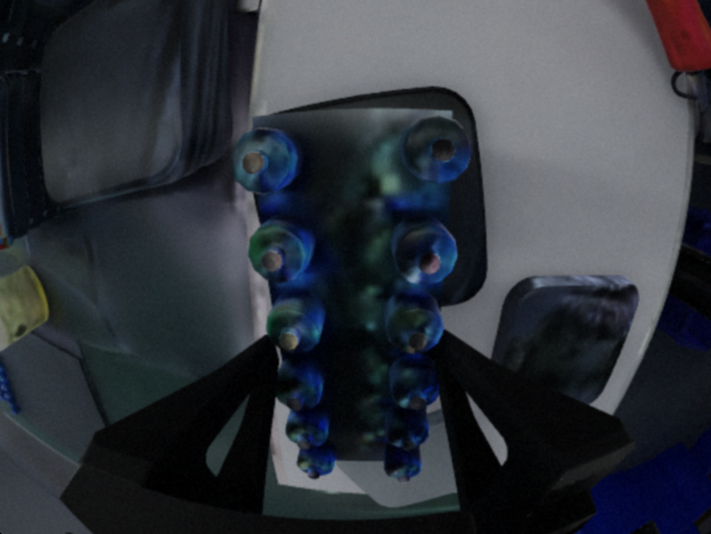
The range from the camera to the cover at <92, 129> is 10 centimetres.
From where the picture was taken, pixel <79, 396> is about 25 centimetres away.
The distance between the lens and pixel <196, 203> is 17 centimetres.
